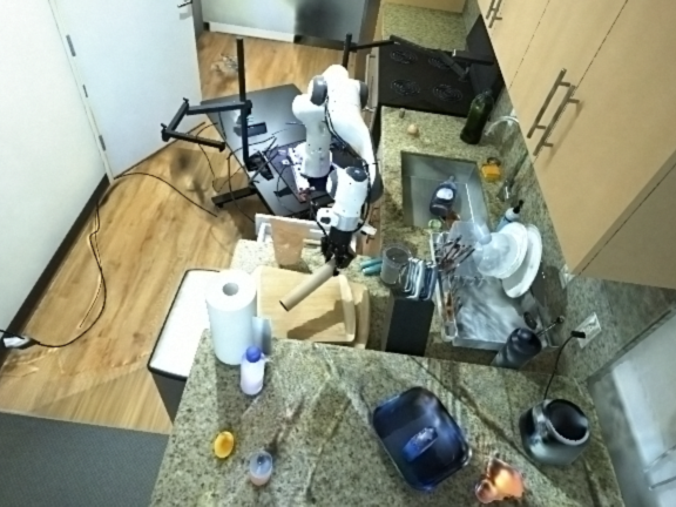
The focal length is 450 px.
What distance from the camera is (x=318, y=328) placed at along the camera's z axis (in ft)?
4.938

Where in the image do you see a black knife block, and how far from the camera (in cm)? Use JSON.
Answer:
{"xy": [403, 331], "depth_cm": 142.2}

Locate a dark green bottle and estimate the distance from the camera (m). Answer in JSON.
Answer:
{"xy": [479, 112], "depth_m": 2.225}

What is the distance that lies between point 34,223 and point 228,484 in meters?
1.893

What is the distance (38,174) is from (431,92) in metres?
2.177

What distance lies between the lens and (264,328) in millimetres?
1201

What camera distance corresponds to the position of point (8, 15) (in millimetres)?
1907

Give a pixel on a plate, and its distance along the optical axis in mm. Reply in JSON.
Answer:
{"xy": [519, 231], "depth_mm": 1671}

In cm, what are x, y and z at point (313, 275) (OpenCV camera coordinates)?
(-7.9, 7.1, 146.8)

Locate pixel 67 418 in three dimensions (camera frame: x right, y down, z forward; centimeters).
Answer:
(-124.7, 76.0, 204.1)

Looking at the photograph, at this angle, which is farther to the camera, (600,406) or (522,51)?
(522,51)

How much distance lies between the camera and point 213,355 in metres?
1.308

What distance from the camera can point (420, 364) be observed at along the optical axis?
54.27 inches

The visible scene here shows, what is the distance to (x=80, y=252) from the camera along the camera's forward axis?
8.669ft

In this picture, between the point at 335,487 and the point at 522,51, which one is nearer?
the point at 335,487

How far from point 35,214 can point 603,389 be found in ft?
8.477

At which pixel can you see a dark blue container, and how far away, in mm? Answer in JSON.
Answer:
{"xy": [453, 452], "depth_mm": 1212}

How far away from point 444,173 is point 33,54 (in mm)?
2080

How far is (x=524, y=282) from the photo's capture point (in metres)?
1.608

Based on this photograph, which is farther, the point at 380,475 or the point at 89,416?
the point at 89,416

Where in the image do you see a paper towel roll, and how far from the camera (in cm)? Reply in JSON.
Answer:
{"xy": [238, 293], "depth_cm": 112.1}

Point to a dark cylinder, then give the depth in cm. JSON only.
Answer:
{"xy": [520, 342], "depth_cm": 135.6}

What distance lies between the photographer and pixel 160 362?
1602 mm
